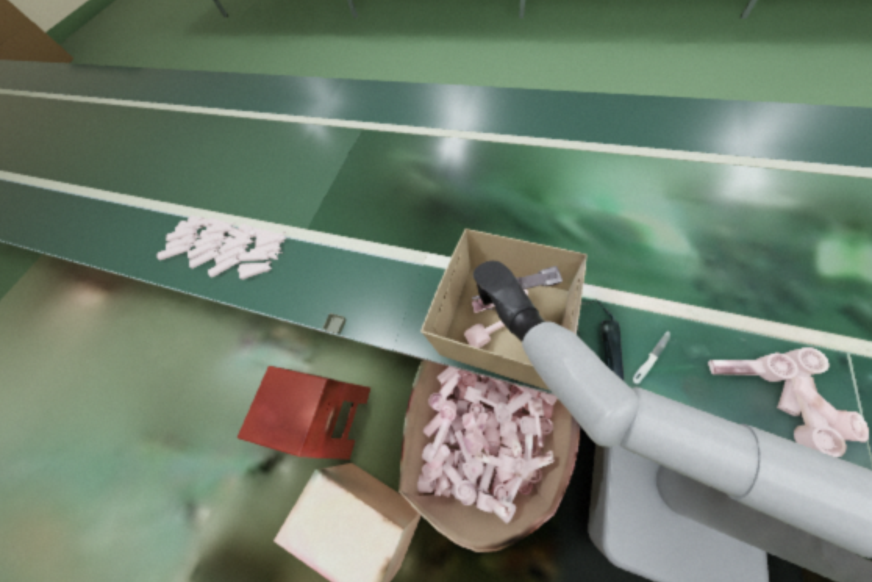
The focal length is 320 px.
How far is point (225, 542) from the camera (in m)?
1.46
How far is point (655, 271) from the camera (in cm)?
98.5
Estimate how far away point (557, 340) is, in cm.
50.8
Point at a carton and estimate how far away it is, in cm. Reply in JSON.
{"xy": [353, 551], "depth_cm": 109.2}
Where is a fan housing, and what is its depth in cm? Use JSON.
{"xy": [860, 432], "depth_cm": 70.8}
